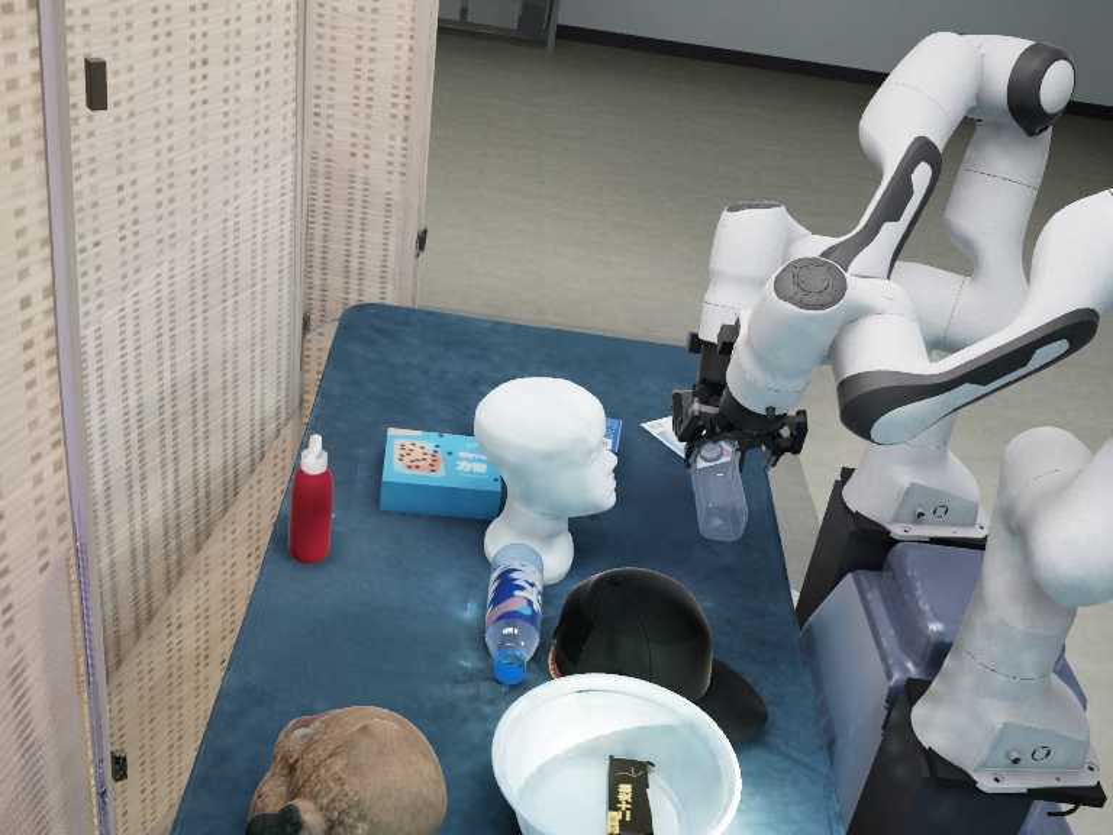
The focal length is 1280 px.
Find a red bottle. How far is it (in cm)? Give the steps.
Pixel: (316, 495)
Endpoints: (290, 514), (331, 516)
Span in the image = sqrt((331 - 290)**2 + (516 - 514)**2) = 41 px
Actual span ~ 5.3 cm
Distance from the camera = focal length * actual span / span in the image = 1280 * 5.3 / 41 = 165.5 cm
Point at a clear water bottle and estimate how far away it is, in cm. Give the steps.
Pixel: (726, 511)
Endpoints: (695, 495), (743, 488)
Span in the image = sqrt((743 - 695)**2 + (495 - 488)**2) = 49 px
Actual span ~ 5.8 cm
Distance from the camera = focal length * actual span / span in the image = 1280 * 5.8 / 49 = 151.5 cm
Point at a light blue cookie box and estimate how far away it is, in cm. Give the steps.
Pixel: (415, 474)
Endpoints: (382, 468), (501, 480)
Span in the image = sqrt((501 - 382)**2 + (480 - 468)**2) = 120 px
Actual span ~ 16.7 cm
Distance from the camera = focal length * actual span / span in the image = 1280 * 16.7 / 120 = 178.1 cm
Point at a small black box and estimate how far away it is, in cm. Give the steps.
Pixel: (622, 774)
Endpoints: (606, 795), (650, 795)
Span in the image = 650 - 606 = 44 px
Actual span ~ 4.9 cm
Distance from the camera = focal length * actual span / span in the image = 1280 * 4.9 / 44 = 142.5 cm
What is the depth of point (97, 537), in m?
1.70
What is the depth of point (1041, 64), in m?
1.62
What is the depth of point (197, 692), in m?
2.09
